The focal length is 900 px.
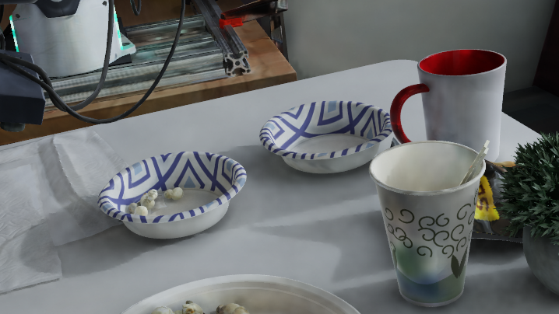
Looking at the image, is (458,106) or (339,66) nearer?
(458,106)

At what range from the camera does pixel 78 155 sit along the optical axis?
1.07 m

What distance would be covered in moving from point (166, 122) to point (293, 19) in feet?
1.68

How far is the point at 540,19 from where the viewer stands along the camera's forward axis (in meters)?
1.76

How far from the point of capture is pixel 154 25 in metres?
1.50

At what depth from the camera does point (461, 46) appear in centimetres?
172.6

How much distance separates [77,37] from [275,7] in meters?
0.34

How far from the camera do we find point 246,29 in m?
1.55

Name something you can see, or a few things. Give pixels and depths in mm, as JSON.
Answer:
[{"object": "patterned bowl", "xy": [189, 169], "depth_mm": 960}, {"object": "paper cup", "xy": [420, 230], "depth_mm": 680}]

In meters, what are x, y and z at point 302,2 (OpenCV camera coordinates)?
(0.041, -0.274, 1.589)

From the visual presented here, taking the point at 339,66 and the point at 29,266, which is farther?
the point at 339,66

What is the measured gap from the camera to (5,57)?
76.6cm

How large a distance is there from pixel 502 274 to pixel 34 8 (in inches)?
31.51

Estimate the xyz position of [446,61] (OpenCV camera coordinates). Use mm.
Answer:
(180, -103, 962)

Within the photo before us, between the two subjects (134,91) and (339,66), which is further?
(339,66)

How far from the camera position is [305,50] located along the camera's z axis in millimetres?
1624

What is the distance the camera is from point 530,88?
177.4cm

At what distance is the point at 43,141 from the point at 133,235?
0.984 feet
